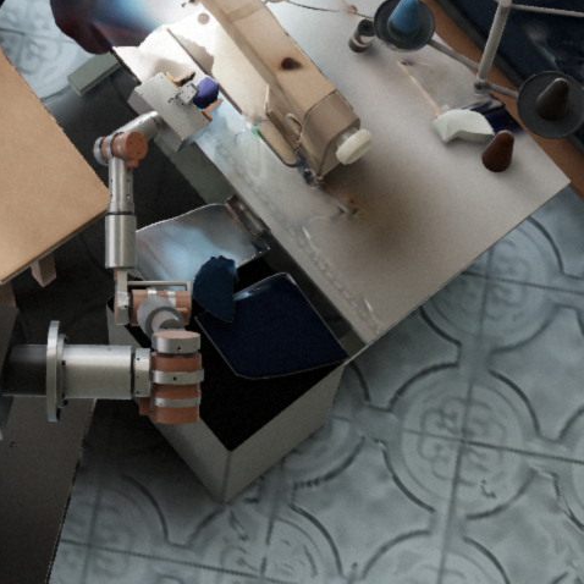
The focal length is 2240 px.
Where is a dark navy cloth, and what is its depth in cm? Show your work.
Position in the image: (216, 287)
Edges: (211, 313), (218, 256)
Size in pixels = sqrt((218 - 211)^2 + (313 - 256)^2) = 57 px
True size ≈ 11.5 cm
Distance = focal length * true size / size in pixels = 2240 * 11.5 / 57 = 451.9 cm
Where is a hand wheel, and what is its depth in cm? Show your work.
Position in the image: (362, 139)
Edges: (338, 158), (366, 130)
Size in pixels = sqrt((366 - 338)^2 + (158 - 130)^2) = 40 px
True size ≈ 7.6 cm
Distance = focal length * true size / size in pixels = 2240 * 7.6 / 40 = 425.6 cm
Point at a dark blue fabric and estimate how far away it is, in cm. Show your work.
Position in the image: (264, 351)
Edges: (230, 368), (313, 307)
Size in pixels = sqrt((313 - 230)^2 + (368 - 307)^2) = 103 px
True size ≈ 20.8 cm
Distance = focal length * true size / size in pixels = 2240 * 20.8 / 103 = 452.3 cm
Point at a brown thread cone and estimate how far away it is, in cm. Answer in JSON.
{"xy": [496, 154], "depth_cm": 439.0}
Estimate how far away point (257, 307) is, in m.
4.456
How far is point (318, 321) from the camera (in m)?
4.476
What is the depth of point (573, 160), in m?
4.825
